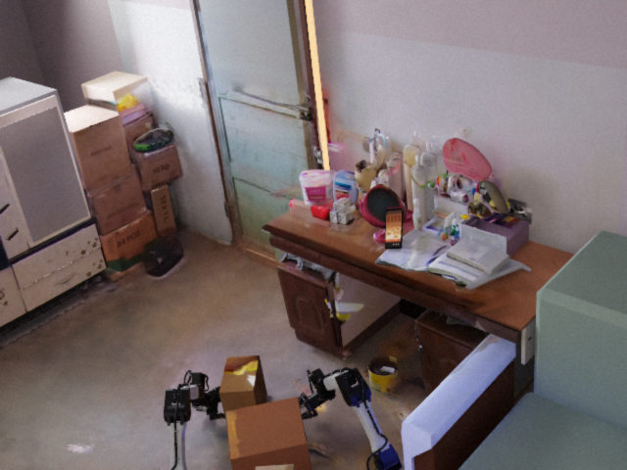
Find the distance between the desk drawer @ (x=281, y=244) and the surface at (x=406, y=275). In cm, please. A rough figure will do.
66 cm.

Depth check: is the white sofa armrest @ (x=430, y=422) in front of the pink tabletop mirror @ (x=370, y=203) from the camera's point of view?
Yes.

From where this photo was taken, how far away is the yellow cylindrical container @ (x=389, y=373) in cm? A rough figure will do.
350 cm.

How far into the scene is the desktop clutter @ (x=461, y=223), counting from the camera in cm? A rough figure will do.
320 cm.

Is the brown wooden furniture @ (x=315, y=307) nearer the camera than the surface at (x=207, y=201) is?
Yes.

